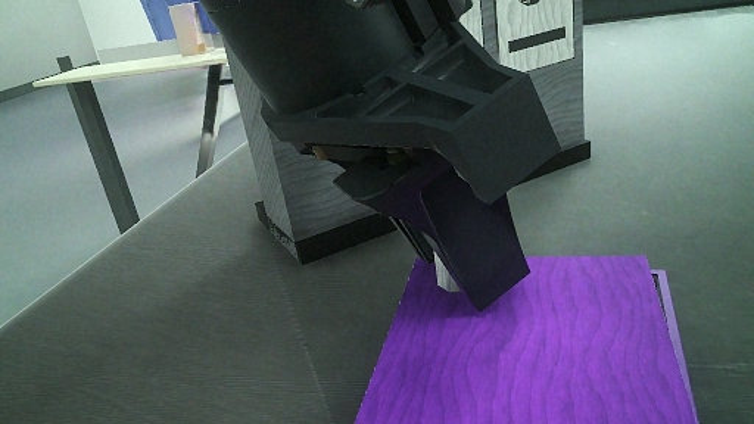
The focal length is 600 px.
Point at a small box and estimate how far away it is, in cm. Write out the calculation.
Location: (195, 27)
Edges: (175, 33), (207, 24)
Apparent size = √((207 - 175)² + (33 - 24)²) = 33 px
True size ≈ 7.6 cm
Depth = focal length · true size / apparent size = 600 · 7.6 / 33 = 138.2 cm
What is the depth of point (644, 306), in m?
0.199
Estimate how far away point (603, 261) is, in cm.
22.8
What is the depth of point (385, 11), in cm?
15.7
